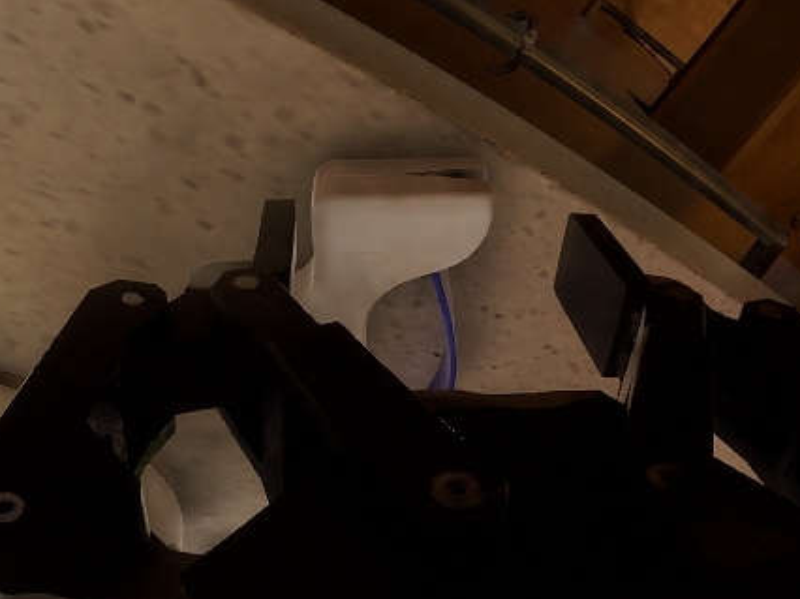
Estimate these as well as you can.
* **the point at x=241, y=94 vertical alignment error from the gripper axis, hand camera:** 1in up.
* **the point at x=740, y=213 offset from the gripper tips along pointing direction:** 5in.
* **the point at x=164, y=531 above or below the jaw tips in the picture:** Below.
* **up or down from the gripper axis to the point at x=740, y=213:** Down.
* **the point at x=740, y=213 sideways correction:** 7in right.
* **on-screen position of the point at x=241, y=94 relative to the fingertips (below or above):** Above.
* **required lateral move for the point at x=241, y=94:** Left.
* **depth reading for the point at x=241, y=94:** 7in.
